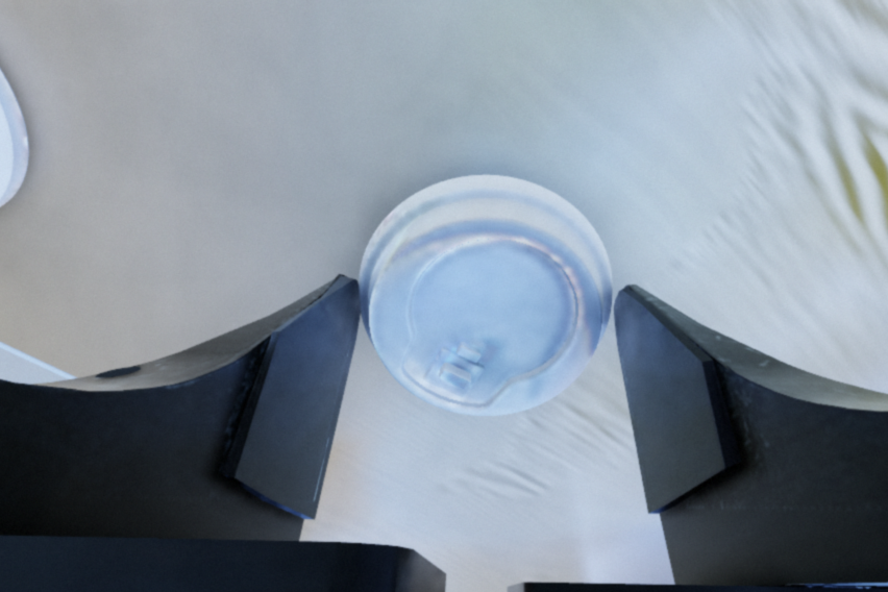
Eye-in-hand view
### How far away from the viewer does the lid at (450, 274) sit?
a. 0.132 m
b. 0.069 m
a.

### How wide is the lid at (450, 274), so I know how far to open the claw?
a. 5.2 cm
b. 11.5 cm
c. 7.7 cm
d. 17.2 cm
c.

